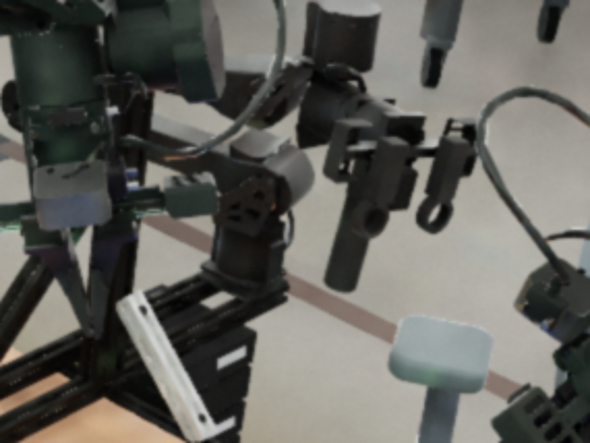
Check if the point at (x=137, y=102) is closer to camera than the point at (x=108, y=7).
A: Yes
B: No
B
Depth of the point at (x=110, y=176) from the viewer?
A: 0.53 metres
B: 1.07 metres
B
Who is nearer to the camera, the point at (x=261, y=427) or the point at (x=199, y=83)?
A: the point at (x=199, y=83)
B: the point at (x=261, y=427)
A
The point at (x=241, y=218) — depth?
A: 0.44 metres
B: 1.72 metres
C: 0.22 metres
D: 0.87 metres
B
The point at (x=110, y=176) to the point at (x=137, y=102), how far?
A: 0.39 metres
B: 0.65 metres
A
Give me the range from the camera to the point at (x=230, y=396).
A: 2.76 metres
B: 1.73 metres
B
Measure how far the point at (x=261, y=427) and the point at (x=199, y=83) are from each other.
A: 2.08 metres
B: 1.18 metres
A
